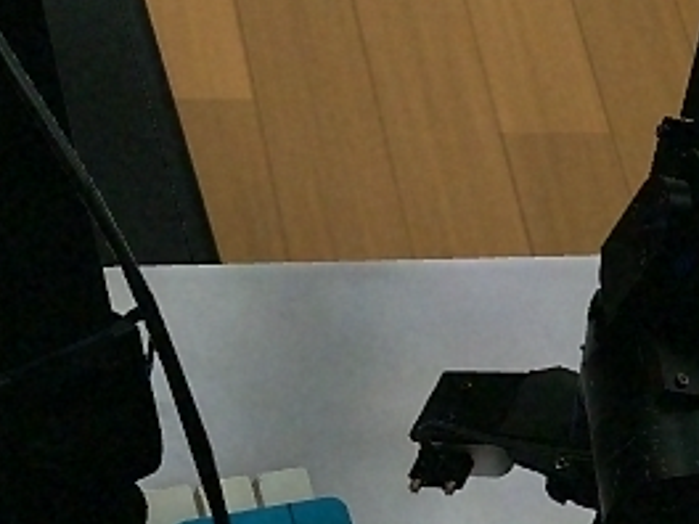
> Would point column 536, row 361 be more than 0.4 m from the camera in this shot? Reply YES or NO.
YES
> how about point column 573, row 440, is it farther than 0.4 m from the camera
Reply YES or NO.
YES
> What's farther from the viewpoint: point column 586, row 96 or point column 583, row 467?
point column 586, row 96
